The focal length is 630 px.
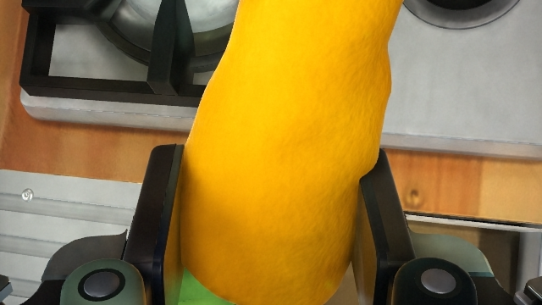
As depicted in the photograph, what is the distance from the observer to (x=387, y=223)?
10.8 centimetres

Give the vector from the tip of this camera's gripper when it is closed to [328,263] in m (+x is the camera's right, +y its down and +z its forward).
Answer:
(0.012, 0.014, -0.016)

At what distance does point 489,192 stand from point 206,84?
115mm

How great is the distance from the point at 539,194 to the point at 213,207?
15.2 cm

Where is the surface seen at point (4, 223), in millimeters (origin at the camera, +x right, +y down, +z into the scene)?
(-120, 32, 284)

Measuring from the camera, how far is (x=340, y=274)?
0.127 metres

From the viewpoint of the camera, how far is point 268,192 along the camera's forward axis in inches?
4.48

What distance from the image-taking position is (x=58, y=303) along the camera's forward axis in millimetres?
96

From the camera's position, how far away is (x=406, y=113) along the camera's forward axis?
228 millimetres

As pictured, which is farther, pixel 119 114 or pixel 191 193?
pixel 119 114

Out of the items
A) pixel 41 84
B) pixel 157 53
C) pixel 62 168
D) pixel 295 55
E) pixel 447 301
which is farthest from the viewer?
pixel 62 168

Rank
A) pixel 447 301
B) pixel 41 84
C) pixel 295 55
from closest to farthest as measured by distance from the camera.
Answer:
pixel 447 301
pixel 295 55
pixel 41 84

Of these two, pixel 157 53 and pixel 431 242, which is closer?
pixel 431 242

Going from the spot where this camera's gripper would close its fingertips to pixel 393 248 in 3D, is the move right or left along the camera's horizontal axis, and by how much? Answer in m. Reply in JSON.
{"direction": "right", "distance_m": 0.020}

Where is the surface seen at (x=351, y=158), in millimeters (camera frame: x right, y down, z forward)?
(15, 1, 115)

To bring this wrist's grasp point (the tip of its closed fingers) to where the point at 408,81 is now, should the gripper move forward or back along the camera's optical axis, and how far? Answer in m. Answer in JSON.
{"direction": "forward", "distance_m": 0.091}

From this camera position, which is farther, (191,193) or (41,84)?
(41,84)

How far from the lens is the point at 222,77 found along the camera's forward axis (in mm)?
120

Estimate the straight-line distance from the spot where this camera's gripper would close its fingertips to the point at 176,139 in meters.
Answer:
0.134

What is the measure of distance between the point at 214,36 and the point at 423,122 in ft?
0.292

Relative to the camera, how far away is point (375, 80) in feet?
0.378

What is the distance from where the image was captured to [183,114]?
25.1cm

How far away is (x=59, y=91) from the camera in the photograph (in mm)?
259

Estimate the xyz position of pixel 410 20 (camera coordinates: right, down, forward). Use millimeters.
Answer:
(51, -49, 232)

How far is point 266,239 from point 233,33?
1.55 inches

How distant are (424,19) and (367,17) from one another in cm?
13.0

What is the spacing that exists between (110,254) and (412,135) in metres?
0.147
